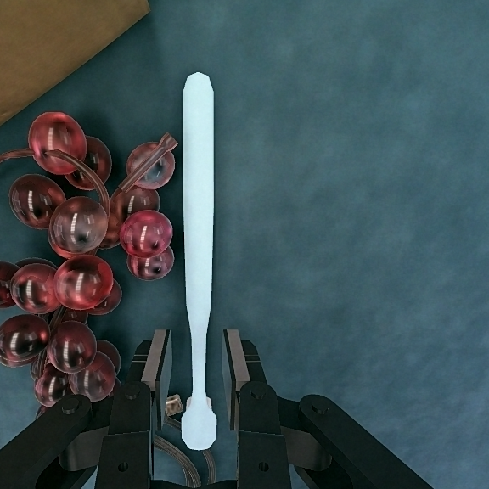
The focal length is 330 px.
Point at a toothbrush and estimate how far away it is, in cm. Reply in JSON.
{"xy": [203, 147], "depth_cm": 14.3}
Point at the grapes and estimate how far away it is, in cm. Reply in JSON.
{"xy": [82, 159], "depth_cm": 12.6}
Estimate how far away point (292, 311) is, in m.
0.175
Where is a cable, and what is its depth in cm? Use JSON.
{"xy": [177, 455], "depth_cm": 19.4}
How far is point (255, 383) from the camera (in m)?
0.114
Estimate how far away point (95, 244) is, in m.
0.115
